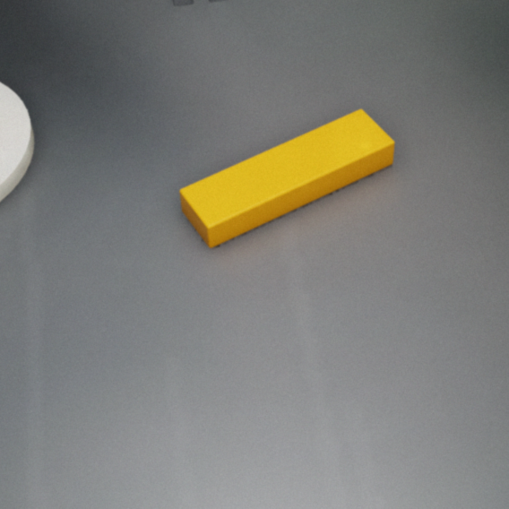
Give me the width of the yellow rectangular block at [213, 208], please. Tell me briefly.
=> Something like 3 cm.
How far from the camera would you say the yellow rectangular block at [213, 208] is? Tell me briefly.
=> I'd estimate 46 cm.
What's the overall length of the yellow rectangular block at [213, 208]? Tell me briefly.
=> I'd say 10 cm.
